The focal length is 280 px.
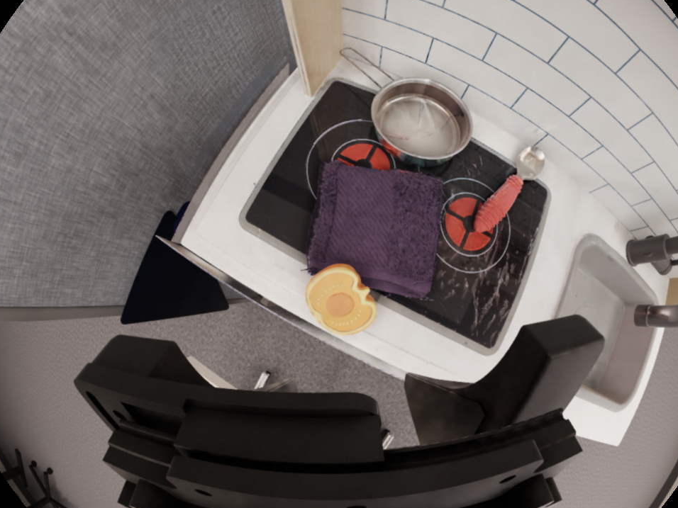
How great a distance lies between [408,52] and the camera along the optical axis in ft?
0.75

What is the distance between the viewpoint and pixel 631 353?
0.23m

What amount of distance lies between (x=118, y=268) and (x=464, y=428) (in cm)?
36.8

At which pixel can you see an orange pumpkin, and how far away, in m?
[347,298], 0.211 m

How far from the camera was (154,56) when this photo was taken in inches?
6.90

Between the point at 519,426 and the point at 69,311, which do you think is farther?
the point at 69,311

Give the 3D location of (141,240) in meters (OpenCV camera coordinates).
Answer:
(-0.248, -0.016, 0.292)

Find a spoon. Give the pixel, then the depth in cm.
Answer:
(528, 164), 24.6 cm

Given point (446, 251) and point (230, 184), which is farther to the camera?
point (230, 184)

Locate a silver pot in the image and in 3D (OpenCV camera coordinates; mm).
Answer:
[428,108], at (93, -154, 258)

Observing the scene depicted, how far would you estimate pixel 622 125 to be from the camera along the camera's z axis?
13.9 cm

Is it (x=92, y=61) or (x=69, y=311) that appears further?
(x=69, y=311)

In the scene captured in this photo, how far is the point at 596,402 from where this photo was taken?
20.7 cm

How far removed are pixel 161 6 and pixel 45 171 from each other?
6.75 inches

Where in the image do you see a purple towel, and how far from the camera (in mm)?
(388,229), 233 mm

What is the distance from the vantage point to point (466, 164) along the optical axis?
0.25 meters

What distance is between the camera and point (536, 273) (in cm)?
23.7

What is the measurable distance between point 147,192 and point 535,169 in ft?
1.43

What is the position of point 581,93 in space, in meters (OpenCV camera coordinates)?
(0.208, -0.139, 0.148)

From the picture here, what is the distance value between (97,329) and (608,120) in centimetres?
159.4

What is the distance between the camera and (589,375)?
27.4cm
